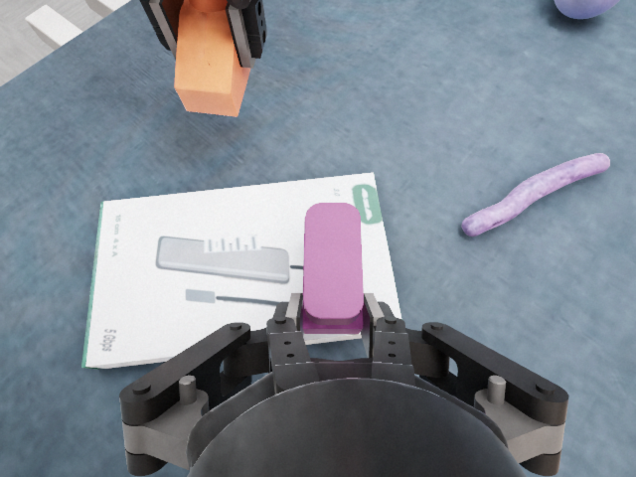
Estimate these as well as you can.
Tell me the distance from the viewpoint to the purple wavy stick @ (537, 188).
Answer: approximately 26.9 centimetres
quick check: the spot at pixel (362, 201) or the spot at pixel (356, 302) closer to cam?
Answer: the spot at pixel (356, 302)
the depth at the spot at pixel (326, 458)?
Answer: approximately 5.3 centimetres
